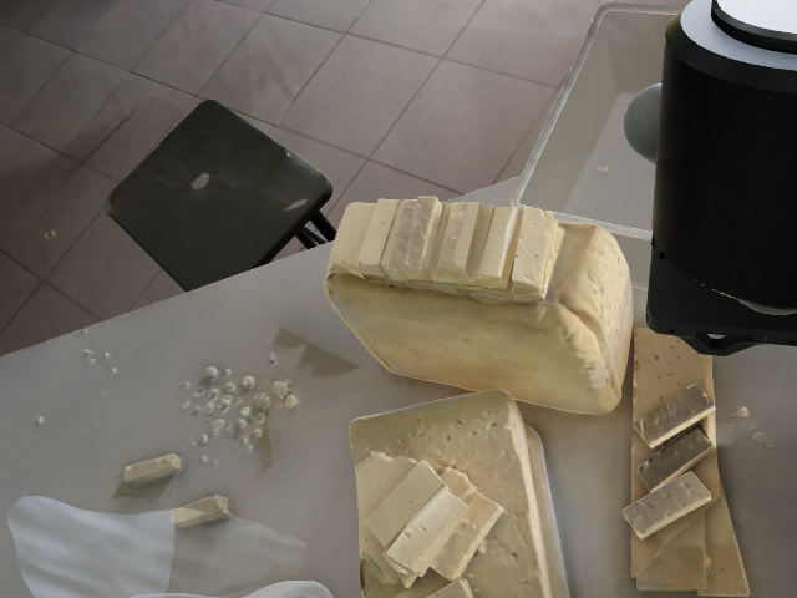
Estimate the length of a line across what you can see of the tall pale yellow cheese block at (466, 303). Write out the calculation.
Real size ≈ 19.8 cm
Edges: (323, 285), (632, 324)
Apparent size = √((632 − 323)² + (324 − 285)²) = 311 px
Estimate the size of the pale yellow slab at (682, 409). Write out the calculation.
Real size ≈ 4.9 cm
Edges: (640, 435), (707, 395)
Apparent size = √((707 − 640)² + (435 − 395)²) = 78 px
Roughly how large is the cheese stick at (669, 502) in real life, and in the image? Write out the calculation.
Real size ≈ 5.0 cm
Edges: (630, 525), (702, 483)
Apparent size = √((702 − 630)² + (525 − 483)²) = 83 px
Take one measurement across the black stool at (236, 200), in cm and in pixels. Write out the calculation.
Real size ≈ 27.6 cm
Edges: (166, 272), (288, 148)
Apparent size = √((288 − 166)² + (272 − 148)²) = 174 px
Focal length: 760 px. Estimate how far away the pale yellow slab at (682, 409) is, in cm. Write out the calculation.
Depth = focal length × real size / apparent size = 760 × 4.9 / 78 = 47.7 cm
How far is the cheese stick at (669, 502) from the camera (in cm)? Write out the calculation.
Depth = focal length × real size / apparent size = 760 × 5.0 / 83 = 45.8 cm
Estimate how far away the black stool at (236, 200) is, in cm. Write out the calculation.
Depth = focal length × real size / apparent size = 760 × 27.6 / 174 = 120.6 cm
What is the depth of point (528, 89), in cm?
170.2
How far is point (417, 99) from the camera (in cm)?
180.7
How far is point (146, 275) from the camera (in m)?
1.840
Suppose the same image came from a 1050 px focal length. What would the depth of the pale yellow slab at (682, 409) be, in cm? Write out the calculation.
Depth = focal length × real size / apparent size = 1050 × 4.9 / 78 = 66.0 cm
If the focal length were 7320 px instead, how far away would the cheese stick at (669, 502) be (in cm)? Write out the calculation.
Depth = focal length × real size / apparent size = 7320 × 5.0 / 83 = 441.0 cm
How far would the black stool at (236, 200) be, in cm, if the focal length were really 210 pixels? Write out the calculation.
Depth = focal length × real size / apparent size = 210 × 27.6 / 174 = 33.3 cm
